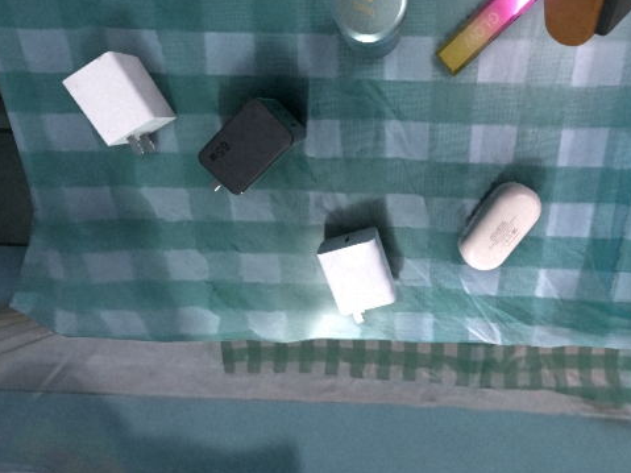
- What's the camera's distance to the yellow pink lighter at column 455, row 59, in millimetres? Tell me briefly.
- Approximately 181 mm.
- I'm checking: point column 522, row 406 further than 370 mm from the camera? Answer yes or no.
- Yes.
- Determine whether the white charger at column 351, row 260 is positioned farther from the camera than point column 12, row 347. Answer yes or no.
- No.
- How far back from the lens is point column 125, row 385, in millimetres? Tell me briefly.
- I'd say 906 mm.
